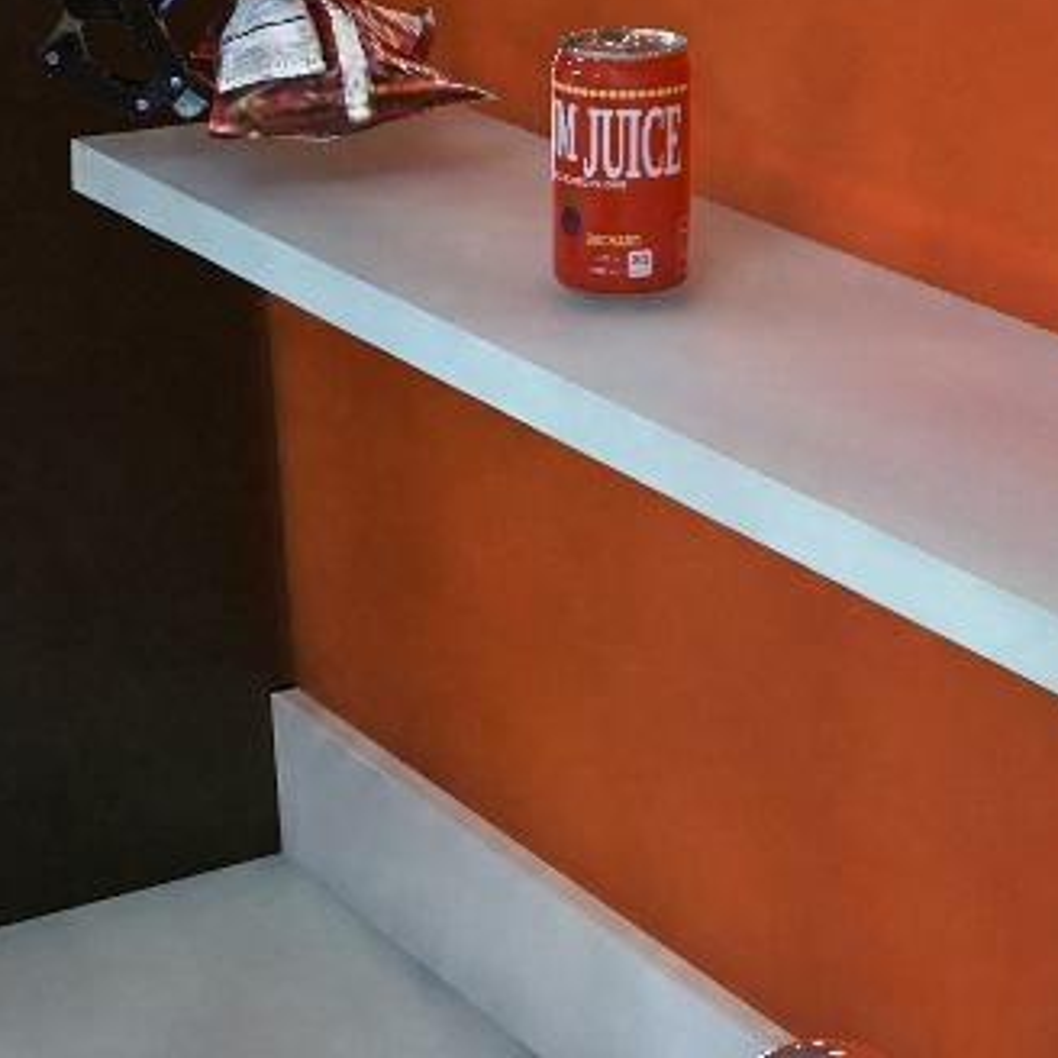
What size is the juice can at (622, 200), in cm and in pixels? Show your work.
Actual size ≈ 11.5 cm
Endpoints: (622, 29), (622, 302)
Size in pixels = 302 - 29 = 273 px
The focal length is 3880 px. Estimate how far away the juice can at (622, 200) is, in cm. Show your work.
Distance = focal length * actual size / size in pixels = 3880 * 11.5 / 273 = 163.4 cm
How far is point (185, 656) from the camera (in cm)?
225.3
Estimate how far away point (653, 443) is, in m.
1.435
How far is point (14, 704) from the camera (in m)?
2.215
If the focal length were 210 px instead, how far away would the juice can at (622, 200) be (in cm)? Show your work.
Distance = focal length * actual size / size in pixels = 210 * 11.5 / 273 = 8.8 cm
